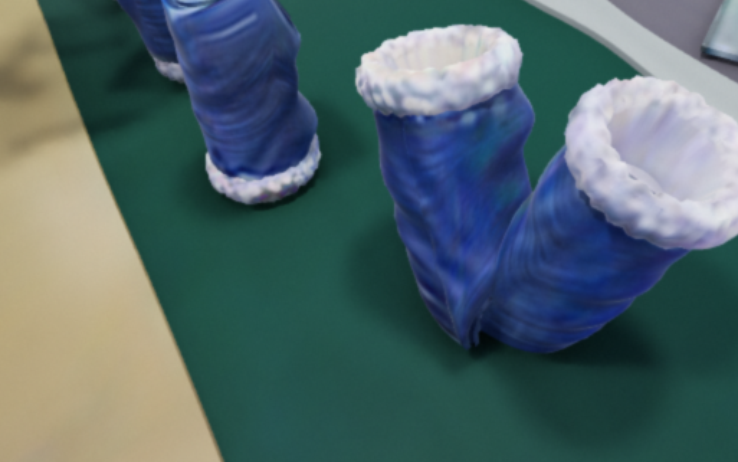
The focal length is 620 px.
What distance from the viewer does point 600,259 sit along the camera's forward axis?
23.2 cm

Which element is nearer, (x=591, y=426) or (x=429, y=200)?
(x=429, y=200)

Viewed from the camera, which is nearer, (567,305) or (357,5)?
(567,305)

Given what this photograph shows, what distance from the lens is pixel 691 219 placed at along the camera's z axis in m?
0.195

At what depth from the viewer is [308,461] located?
0.298 meters

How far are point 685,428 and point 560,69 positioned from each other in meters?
0.273

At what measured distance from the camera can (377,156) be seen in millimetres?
417

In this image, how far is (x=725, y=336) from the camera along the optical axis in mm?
307

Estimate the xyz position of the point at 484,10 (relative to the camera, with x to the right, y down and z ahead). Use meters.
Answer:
(0.099, -0.189, 0.511)

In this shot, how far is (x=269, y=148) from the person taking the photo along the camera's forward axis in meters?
0.372

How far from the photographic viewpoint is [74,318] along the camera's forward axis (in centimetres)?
35.7

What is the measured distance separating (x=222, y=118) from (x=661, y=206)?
0.247m

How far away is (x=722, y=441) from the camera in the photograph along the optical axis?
27.7cm

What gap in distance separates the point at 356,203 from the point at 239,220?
0.073m

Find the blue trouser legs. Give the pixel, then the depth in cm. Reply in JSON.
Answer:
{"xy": [475, 118], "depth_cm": 24.6}

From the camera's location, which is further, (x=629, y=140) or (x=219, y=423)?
(x=219, y=423)

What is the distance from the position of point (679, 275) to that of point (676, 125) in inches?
5.16

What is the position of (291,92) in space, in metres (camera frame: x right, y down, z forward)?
(-0.044, -0.080, 0.355)
